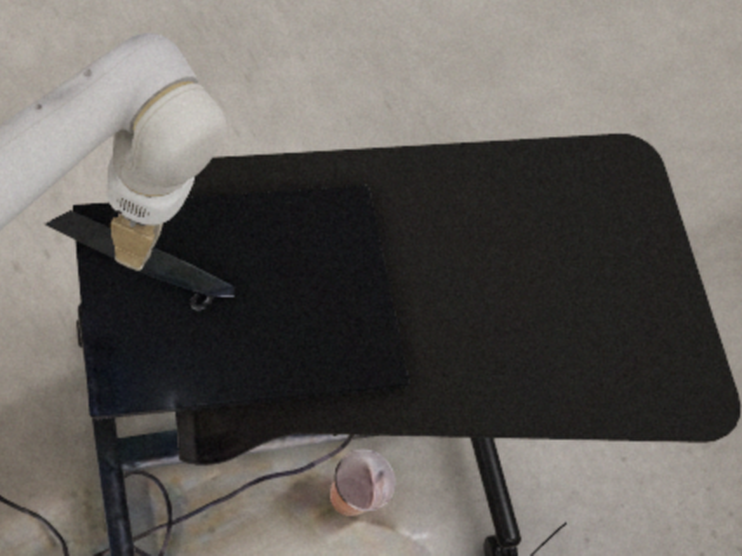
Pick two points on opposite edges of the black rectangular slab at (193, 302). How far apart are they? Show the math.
Actual size ≈ 35.9 cm
Opposite edges: (81, 314), (389, 284)
Apparent size = √((389 − 81)² + (314 − 284)²) = 309 px
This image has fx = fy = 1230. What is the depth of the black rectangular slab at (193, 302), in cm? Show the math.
Distance from the camera = focal length × actual size ÷ apparent size = 1230 × 35.9 ÷ 309 = 142.9 cm
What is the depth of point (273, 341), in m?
1.39
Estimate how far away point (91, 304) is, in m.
1.38
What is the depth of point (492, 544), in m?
1.95
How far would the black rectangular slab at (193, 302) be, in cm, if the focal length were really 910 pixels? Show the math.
Distance from the camera = focal length × actual size ÷ apparent size = 910 × 35.9 ÷ 309 = 105.7 cm
